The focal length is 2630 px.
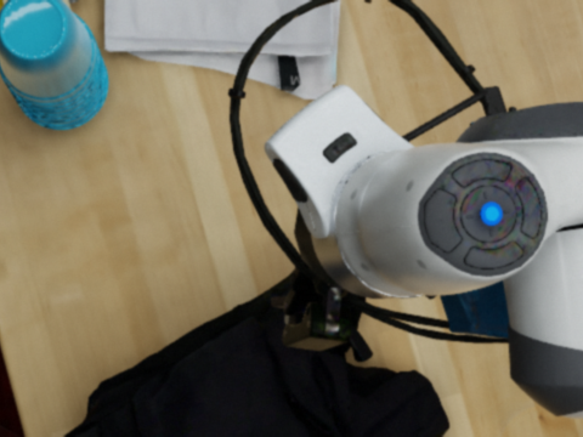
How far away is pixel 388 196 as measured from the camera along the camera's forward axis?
58.37 inches

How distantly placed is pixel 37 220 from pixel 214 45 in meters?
0.195

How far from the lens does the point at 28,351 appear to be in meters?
2.053

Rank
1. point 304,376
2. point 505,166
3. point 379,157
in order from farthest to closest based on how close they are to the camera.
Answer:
1. point 304,376
2. point 379,157
3. point 505,166

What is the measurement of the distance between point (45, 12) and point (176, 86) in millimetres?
252

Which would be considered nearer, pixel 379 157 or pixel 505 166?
pixel 505 166

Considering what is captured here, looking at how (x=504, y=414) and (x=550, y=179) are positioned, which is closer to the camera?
(x=550, y=179)

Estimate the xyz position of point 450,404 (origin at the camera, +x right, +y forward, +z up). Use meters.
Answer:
(0.123, 2.050, -0.145)

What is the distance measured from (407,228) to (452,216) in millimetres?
28

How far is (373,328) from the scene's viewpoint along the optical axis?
2.056 metres

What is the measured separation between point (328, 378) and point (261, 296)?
8.6cm

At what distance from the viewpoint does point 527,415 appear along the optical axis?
2049 mm

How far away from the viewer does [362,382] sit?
2026 mm

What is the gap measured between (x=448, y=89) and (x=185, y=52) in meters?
0.210

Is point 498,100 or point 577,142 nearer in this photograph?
point 577,142

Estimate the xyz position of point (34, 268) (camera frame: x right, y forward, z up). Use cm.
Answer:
(-20.1, 206.0, -3.9)

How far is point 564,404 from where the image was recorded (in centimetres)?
152.3

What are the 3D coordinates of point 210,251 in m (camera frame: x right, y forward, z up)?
(-0.063, 2.062, -0.026)

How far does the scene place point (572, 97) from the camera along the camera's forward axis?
2.078 meters

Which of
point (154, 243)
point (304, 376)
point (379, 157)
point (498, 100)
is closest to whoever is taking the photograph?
point (379, 157)

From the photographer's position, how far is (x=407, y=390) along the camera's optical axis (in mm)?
2009

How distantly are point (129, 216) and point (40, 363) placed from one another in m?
0.134

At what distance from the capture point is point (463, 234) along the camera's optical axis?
4.747 ft
